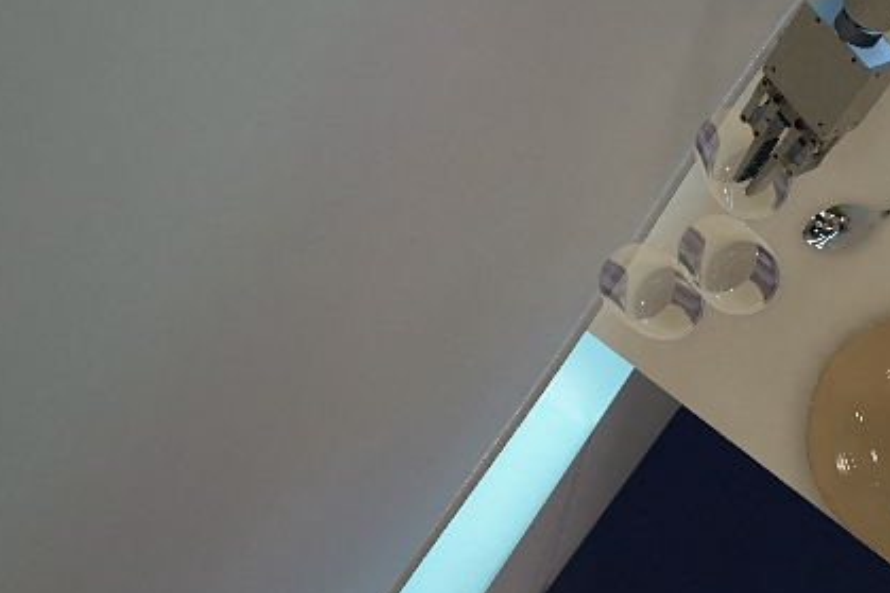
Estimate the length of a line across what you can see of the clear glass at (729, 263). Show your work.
Real size ~ 7.0 cm
Edge pixels: (700, 293), (757, 235)
Size in the image = sqrt((757 - 700)**2 + (293 - 235)**2) = 81 px
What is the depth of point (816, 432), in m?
1.198
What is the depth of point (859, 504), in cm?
117.4
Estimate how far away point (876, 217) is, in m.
1.225
